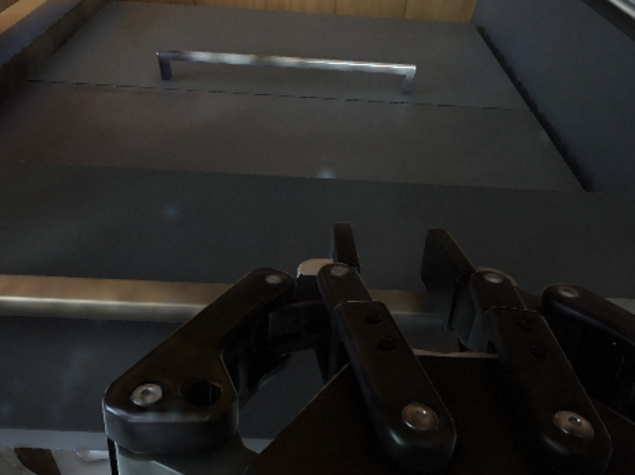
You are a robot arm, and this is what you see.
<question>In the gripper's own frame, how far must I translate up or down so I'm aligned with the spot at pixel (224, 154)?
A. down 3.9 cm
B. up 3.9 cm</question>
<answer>A. down 3.9 cm</answer>
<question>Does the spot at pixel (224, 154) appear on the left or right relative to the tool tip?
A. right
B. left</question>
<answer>B. left</answer>
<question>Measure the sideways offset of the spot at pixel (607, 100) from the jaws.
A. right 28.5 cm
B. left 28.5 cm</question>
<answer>A. right 28.5 cm</answer>
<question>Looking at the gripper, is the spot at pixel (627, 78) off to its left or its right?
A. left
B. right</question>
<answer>B. right</answer>
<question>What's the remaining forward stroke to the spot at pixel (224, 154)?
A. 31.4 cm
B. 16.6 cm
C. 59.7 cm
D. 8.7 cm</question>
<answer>A. 31.4 cm</answer>
